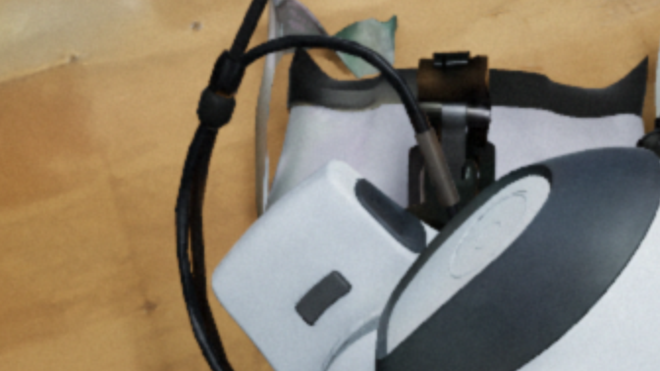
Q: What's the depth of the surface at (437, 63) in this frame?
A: Roughly 704 mm.
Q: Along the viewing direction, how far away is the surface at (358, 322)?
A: Roughly 584 mm.
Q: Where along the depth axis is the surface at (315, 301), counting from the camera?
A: Roughly 586 mm.
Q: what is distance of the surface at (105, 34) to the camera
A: Roughly 911 mm.
